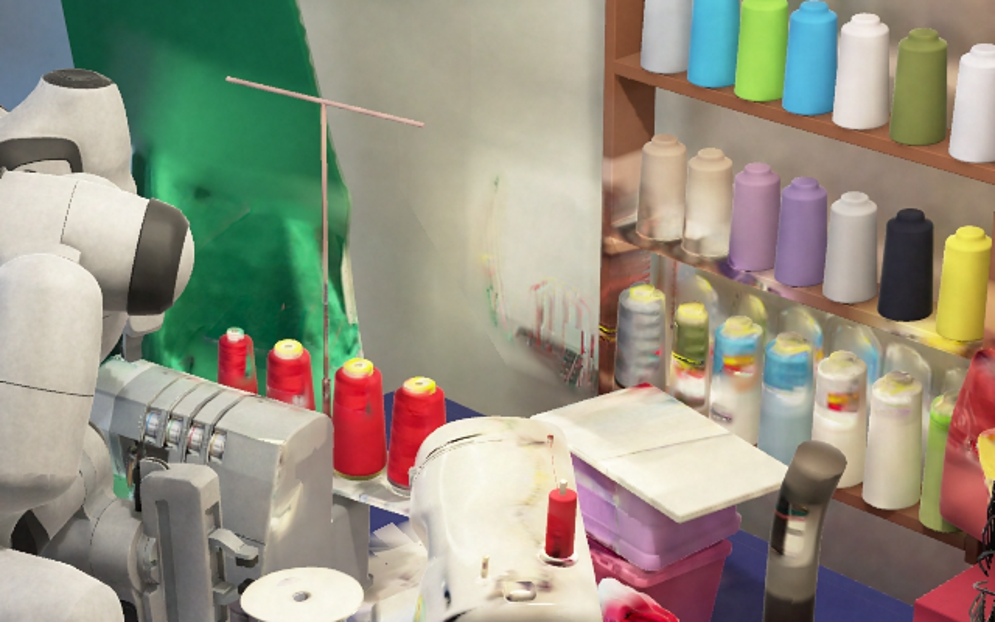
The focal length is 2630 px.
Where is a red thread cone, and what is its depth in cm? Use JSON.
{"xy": [355, 400], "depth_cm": 276.9}
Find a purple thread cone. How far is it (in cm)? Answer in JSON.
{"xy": [796, 204], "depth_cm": 282.6}
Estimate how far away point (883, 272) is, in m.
2.77
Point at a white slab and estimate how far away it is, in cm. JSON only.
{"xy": [630, 433], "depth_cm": 278.1}
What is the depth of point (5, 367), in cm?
215.8
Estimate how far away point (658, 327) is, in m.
3.05
